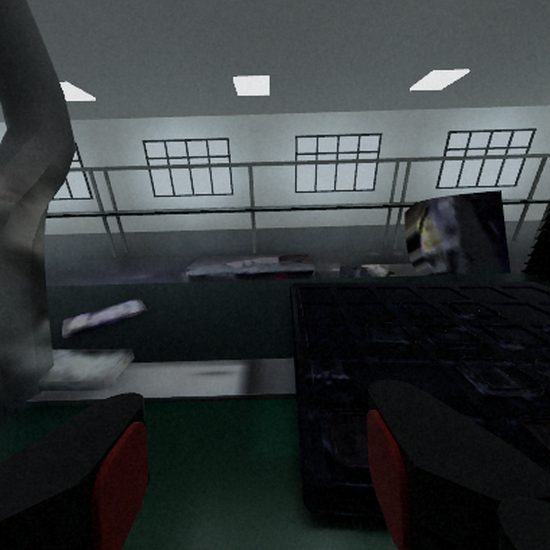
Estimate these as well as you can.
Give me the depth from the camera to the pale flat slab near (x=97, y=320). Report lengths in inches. approximately 12.8 inches
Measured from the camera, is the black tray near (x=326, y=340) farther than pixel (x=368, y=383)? yep
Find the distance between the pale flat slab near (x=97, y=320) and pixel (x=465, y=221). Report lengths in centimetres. approximately 86.8 centimetres
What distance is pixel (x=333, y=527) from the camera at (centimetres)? approximately 13.0 centimetres
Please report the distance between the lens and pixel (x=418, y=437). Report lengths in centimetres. approximately 7.2 centimetres
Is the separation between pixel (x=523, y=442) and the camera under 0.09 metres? nope
